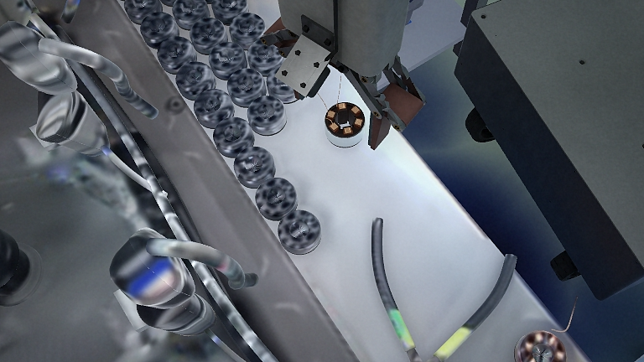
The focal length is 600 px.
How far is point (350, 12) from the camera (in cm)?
34.6
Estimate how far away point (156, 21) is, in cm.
58.6
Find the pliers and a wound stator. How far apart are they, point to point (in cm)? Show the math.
Pliers: pixel (386, 293), depth ≈ 47.0 cm
Wound stator: pixel (337, 111), depth ≈ 52.7 cm
Offset across the image ≈ 15.5 cm
Depth offset = 52.7 − 47.0 = 5.7 cm
Distance = √(offset across the image² + depth offset²) = √(15.5² + 5.7²) = 16.5 cm
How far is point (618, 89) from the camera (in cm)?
104.7
